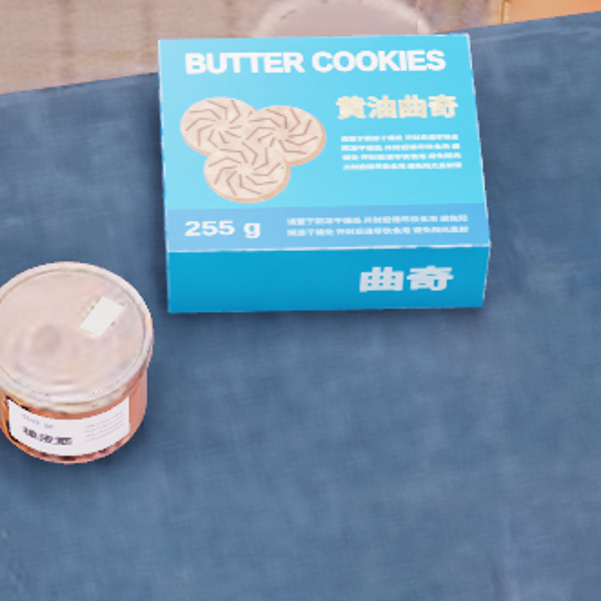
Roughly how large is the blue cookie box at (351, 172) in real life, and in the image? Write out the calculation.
Real span ≈ 16.2 cm
Opposite edges: (162, 176), (482, 170)
Apparent span = sqrt((482 - 162)^2 + (176 - 170)^2) = 320 px
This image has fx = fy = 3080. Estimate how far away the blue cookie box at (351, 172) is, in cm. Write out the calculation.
Distance = focal length * real span / apparent span = 3080 * 16.2 / 320 = 155.9 cm
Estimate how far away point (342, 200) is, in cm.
154.8
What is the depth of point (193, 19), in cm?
230.8
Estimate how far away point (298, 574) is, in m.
1.50
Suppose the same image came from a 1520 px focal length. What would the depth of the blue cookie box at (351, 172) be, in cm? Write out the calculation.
Distance = focal length * real span / apparent span = 1520 * 16.2 / 320 = 77.0 cm
